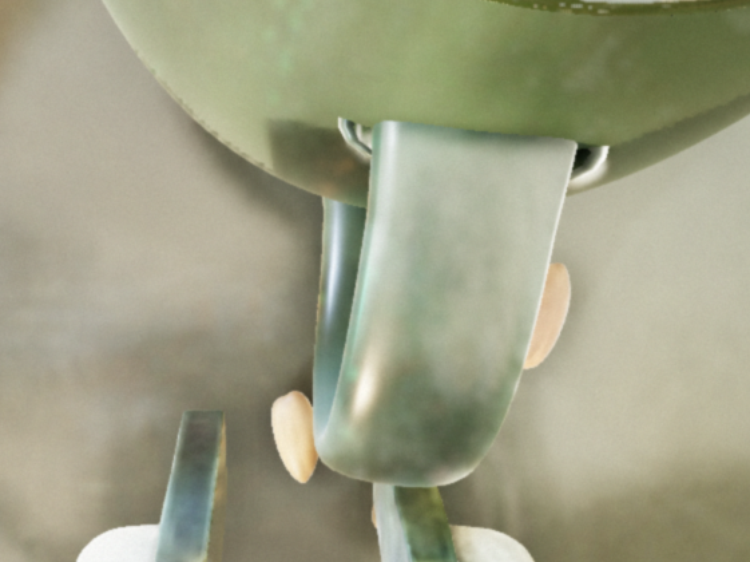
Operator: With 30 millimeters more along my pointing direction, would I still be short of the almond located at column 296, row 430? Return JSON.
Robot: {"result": false}
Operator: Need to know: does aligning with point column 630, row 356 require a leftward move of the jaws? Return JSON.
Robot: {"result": false}
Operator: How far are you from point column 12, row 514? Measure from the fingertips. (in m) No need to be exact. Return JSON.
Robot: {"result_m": 0.06}
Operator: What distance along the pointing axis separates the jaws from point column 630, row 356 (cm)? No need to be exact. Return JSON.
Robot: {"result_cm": 2}
